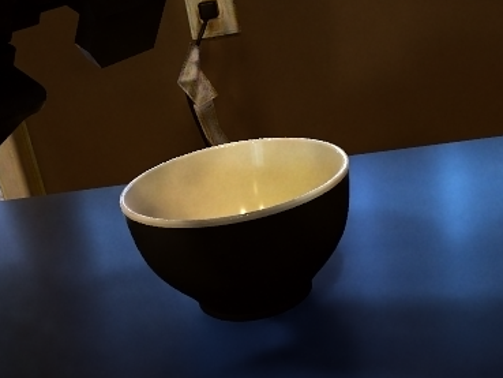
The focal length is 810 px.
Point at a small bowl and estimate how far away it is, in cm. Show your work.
Position in the image: (267, 244)
Edges: (139, 252), (348, 210)
Apparent size = √((348 - 139)² + (252 - 210)²) = 213 px
True size ≈ 9.8 cm
Distance = focal length × true size / apparent size = 810 × 9.8 / 213 = 37.3 cm
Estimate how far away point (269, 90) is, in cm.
118.7
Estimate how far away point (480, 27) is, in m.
1.11
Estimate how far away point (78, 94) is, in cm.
122.8
